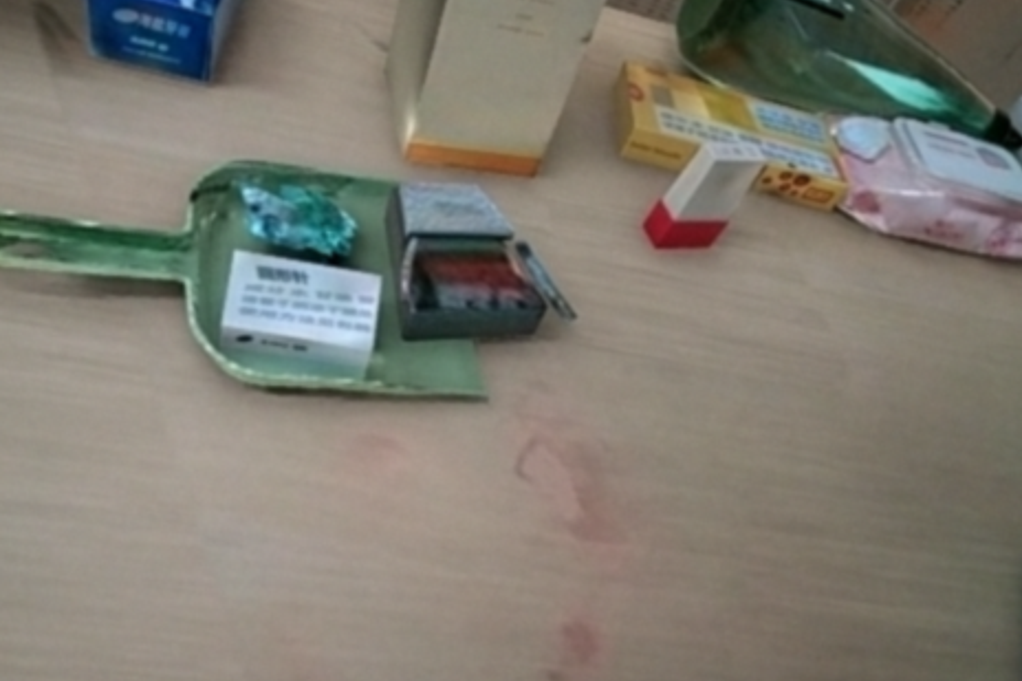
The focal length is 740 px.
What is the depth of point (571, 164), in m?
0.439
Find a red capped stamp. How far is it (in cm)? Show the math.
Location: (714, 201)
Edge pixels: (664, 248), (748, 143)
Size in the image = √((748 − 664)² + (248 − 143)²) = 134 px
True size ≈ 7.0 cm
Distance = focal length × true size / size in the image = 740 × 7.0 / 134 = 38.7 cm
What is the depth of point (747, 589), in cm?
28.9
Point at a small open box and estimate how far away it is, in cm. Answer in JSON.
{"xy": [481, 296], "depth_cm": 31.5}
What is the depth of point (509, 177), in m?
0.415
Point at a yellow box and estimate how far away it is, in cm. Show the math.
Location: (650, 124)
Edge pixels: (615, 105), (847, 171)
Size in the image = √((847 − 615)² + (171 − 105)²) = 241 px
True size ≈ 15.2 cm
Distance = focal length × true size / size in the image = 740 × 15.2 / 241 = 46.7 cm
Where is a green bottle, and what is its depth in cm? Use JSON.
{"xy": [813, 58], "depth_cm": 47.8}
